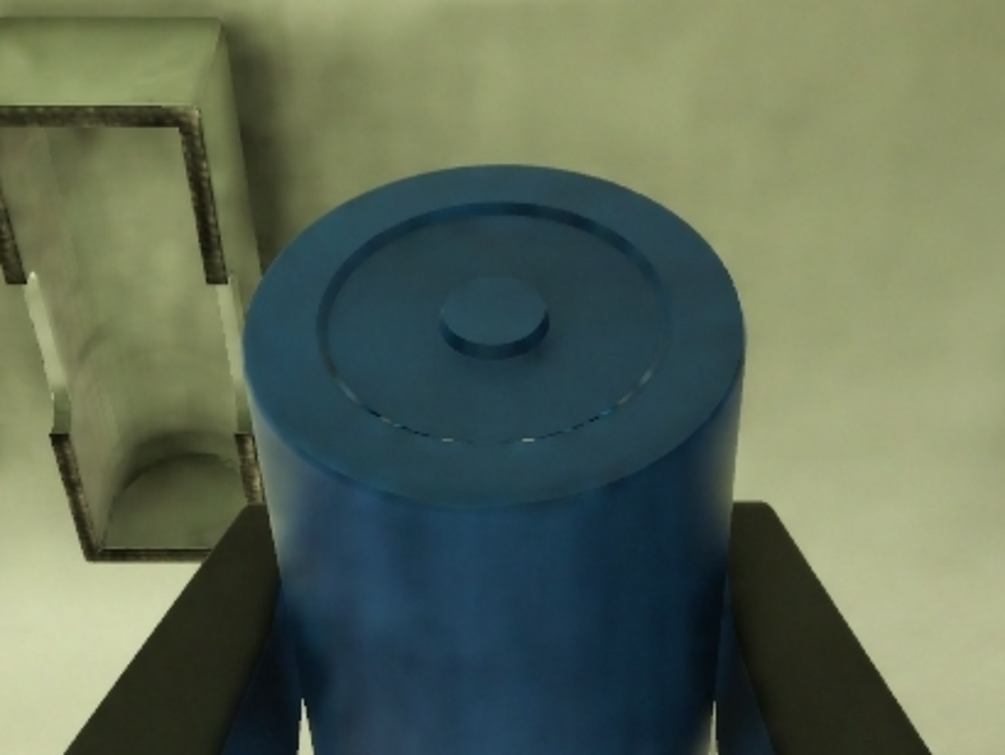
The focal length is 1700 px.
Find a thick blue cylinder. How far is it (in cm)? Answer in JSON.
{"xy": [557, 515], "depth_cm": 9.9}
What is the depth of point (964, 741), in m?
0.212
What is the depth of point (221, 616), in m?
0.119
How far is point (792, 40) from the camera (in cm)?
14.3
